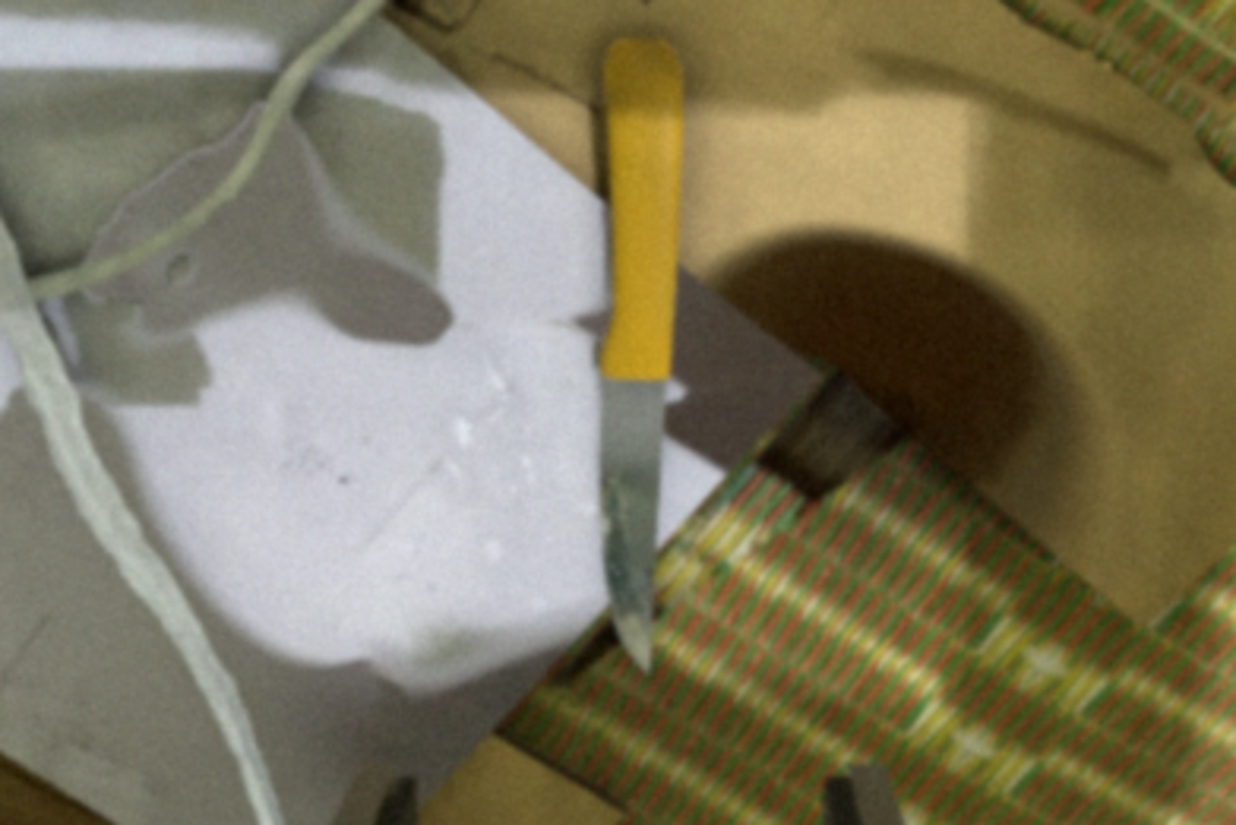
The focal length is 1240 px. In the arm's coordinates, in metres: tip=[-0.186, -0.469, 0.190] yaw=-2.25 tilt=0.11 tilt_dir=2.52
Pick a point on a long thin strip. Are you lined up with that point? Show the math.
Long thin strip: pixel (146, 580)
Where the gripper would land: (646, 274)
Error right in the picture ≈ -0.144 m
Error up in the picture ≈ -0.088 m
Picture right, in the arm's axes = (cos(yaw), sin(yaw)) = (cos(-2.25), sin(-2.25)) = (-0.628, -0.778)
Picture up, in the arm's axes = (-sin(yaw), cos(yaw)) = (0.778, -0.628)
Move = error right × picture right + error up × picture up = -0.144 × (-0.628, -0.778) + (-0.088) × (0.778, -0.628) = (0.022, 0.167) m
Target = tip + move = (-0.186, -0.469) + (0.022, 0.167) = (-0.164, -0.302) m
Distance to move = √(0.022² + 0.167²) = 0.168 m
Lined up (within 0.02 m)? 0.168 ≥ 0.02, so no
